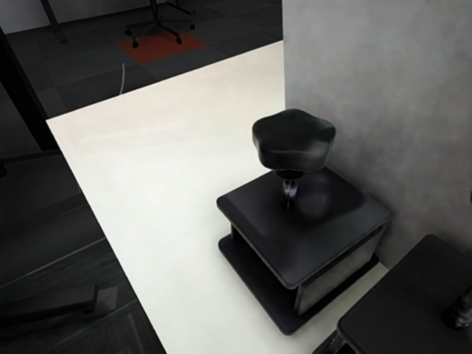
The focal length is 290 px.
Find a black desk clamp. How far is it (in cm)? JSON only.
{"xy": [286, 258], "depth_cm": 16.8}
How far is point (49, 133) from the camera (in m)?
1.222
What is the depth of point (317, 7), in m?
0.165
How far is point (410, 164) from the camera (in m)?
0.163
